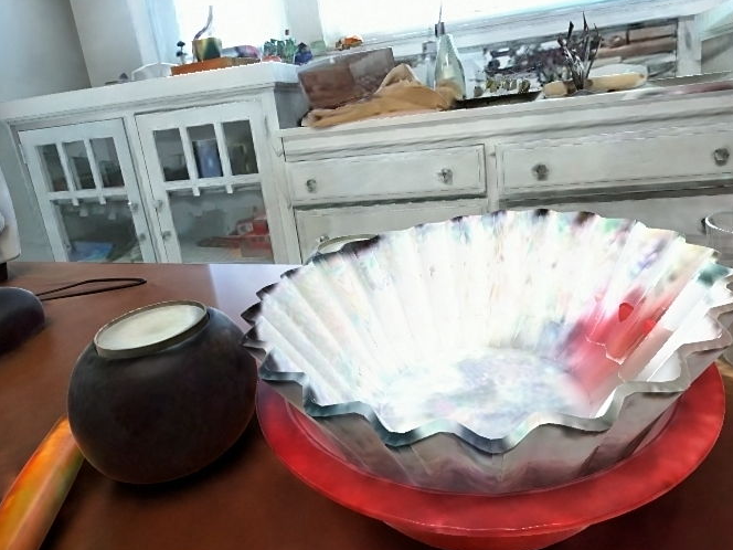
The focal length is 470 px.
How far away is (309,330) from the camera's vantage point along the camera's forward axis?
177mm

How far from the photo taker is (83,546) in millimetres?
169

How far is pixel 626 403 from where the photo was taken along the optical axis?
0.10 m

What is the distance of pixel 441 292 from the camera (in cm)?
22.1

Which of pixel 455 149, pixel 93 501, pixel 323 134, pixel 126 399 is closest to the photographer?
pixel 126 399

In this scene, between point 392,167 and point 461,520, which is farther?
point 392,167

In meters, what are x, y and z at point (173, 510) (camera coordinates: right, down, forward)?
(-0.066, 0.081, 0.177)

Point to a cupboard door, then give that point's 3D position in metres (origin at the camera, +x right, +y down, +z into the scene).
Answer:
(256,207), at (-0.378, -0.250, 1.641)

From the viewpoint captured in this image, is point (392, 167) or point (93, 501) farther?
point (392, 167)

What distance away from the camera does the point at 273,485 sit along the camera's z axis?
18.0 centimetres

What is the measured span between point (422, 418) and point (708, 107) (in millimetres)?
1438

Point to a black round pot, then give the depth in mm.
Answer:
(198, 393), 172 mm

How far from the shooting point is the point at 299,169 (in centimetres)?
149.4

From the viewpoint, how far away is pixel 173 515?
175mm

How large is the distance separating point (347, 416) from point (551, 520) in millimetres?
46

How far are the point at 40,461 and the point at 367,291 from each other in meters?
0.14

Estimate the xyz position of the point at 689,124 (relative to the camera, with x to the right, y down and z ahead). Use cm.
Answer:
(88.9, -41.7, 119.6)

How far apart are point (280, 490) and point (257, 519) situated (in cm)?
1.2

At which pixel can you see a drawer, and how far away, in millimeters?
(358, 183), 1460 millimeters

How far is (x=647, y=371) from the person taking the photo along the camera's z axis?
0.463ft
